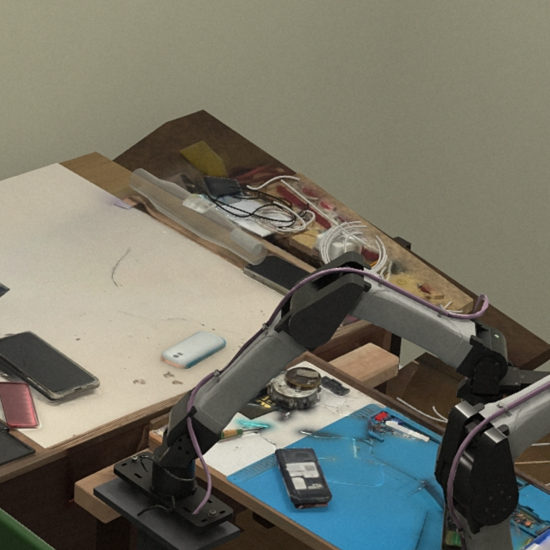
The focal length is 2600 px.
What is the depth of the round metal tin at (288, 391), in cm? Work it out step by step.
Actual size ≈ 7.0 cm
Edge pixels: (272, 384), (313, 402)
Size in the image = √((313 − 272)² + (402 − 384)²) = 45 px
Depth = focal length × actual size / size in the image = 2600 × 7.0 / 45 = 404.4 cm
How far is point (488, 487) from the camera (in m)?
3.12
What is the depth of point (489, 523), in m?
3.15
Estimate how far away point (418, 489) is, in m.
3.88
